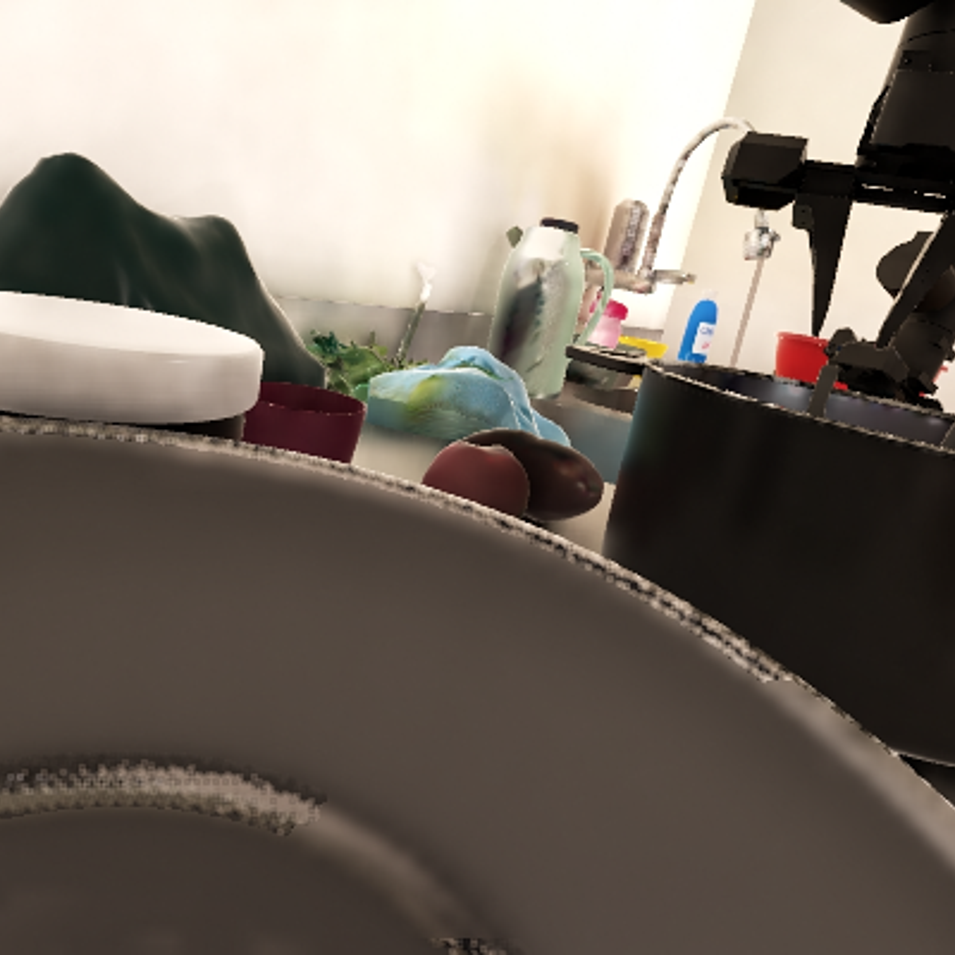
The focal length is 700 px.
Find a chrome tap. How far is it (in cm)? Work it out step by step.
Position in the image: (621, 259)
Edge pixels: (621, 200), (654, 291)
Size in pixels = √((654 − 621)² + (291 − 200)²) = 97 px
True size ≈ 17.7 cm
Depth = focal length × true size / size in pixels = 700 × 17.7 / 97 = 127.7 cm
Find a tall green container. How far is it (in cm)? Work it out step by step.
Position in the image: (552, 278)
Edge pixels: (536, 398), (564, 231)
Size in pixels = √((564 − 536)² + (398 − 231)²) = 169 px
True size ≈ 21.5 cm
Depth = focal length × true size / size in pixels = 700 × 21.5 / 169 = 89.1 cm
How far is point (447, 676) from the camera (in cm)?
15.9
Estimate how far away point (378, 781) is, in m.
0.17
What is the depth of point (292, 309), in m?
0.63
